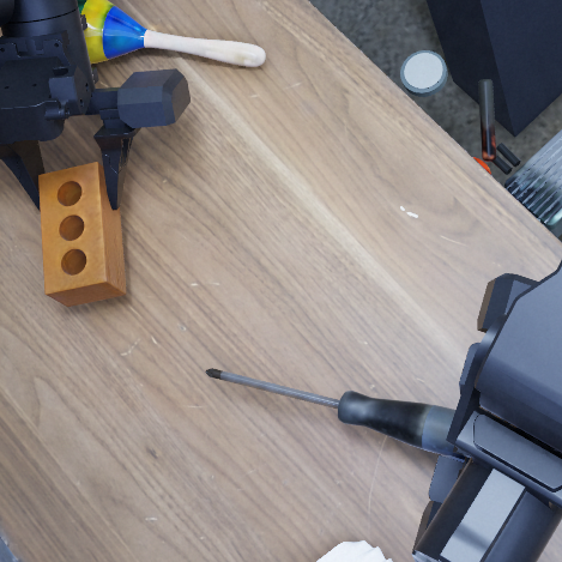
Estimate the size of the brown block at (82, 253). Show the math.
Real span ≈ 10.5 cm
Endpoints: (76, 166), (86, 302)
Span in pixels = √((86 - 76)² + (302 - 166)²) = 136 px
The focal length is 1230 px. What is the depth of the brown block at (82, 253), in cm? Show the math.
Distance from the camera = focal length · real span / span in pixels = 1230 · 10.5 / 136 = 95.0 cm
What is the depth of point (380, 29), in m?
1.989
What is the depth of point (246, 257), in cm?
96.0
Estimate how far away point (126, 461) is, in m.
0.930
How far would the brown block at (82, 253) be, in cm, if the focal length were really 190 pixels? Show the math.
Distance from the camera = focal length · real span / span in pixels = 190 · 10.5 / 136 = 14.7 cm
